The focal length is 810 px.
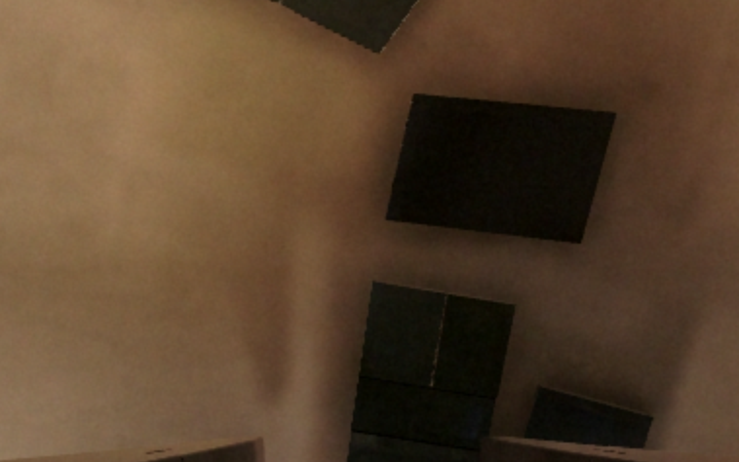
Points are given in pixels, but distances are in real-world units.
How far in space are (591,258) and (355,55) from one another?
0.062 m

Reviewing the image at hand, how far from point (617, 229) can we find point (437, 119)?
4.3 centimetres

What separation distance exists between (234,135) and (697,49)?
9.0 cm

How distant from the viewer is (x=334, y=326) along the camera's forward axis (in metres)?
0.166

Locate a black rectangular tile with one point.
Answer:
[511,147]

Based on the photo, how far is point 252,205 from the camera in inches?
6.40

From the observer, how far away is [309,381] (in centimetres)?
16.8

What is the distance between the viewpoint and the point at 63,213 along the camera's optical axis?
0.162 metres

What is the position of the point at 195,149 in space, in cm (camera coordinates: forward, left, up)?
(16.1, 3.4, 1.6)

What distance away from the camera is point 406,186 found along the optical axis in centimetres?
16.0

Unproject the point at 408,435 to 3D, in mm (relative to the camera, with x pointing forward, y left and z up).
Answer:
(167, -8, -43)

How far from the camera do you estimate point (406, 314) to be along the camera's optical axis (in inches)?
6.44

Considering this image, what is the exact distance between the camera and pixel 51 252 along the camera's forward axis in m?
0.163

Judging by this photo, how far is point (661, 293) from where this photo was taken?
0.167 metres

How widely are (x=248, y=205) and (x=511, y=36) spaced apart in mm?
60
